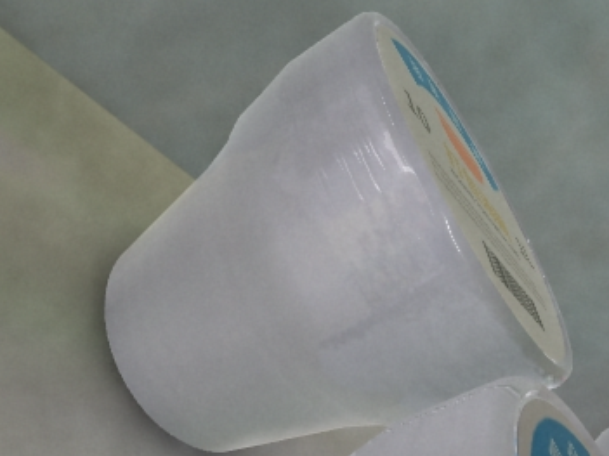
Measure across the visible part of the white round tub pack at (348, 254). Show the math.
Real size ~ 15.8 cm
Edge pixels: (118, 370), (498, 180)
Size in the image = sqrt((498 - 118)**2 + (370 - 180)**2) = 425 px
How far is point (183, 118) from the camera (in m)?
0.323
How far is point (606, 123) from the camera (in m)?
0.367
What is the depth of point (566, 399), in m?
0.646
